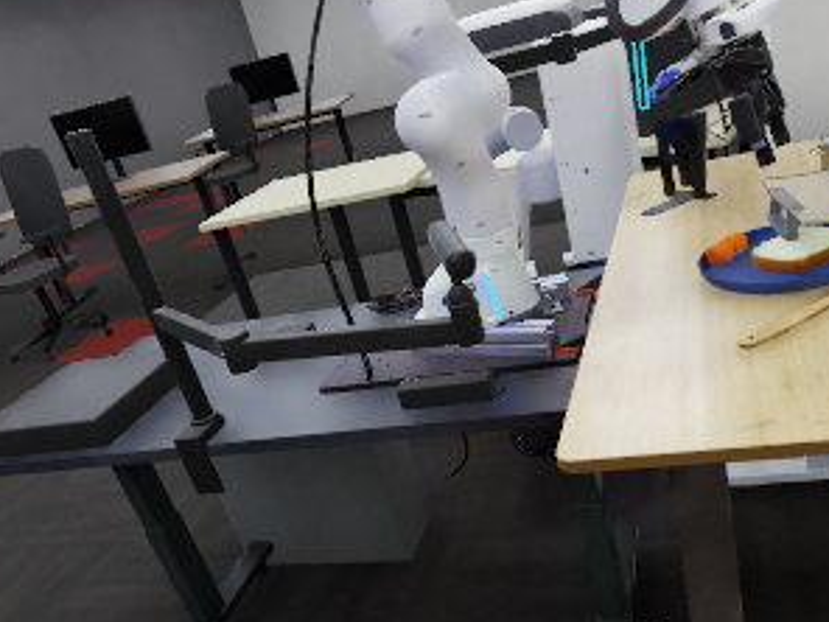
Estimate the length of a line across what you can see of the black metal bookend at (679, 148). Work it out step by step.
Physical size ~ 16.5 cm
Edges: (679, 117), (679, 204)
Size in the image = 204 - 117 = 87 px
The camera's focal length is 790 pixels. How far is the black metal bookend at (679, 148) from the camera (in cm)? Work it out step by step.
Depth = focal length * physical size / size in the image = 790 * 16.5 / 87 = 149.8 cm
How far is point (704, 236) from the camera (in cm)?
133.6
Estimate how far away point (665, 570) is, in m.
1.875
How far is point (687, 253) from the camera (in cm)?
128.5
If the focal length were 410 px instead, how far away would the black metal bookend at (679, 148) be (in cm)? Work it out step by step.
Depth = focal length * physical size / size in the image = 410 * 16.5 / 87 = 77.8 cm
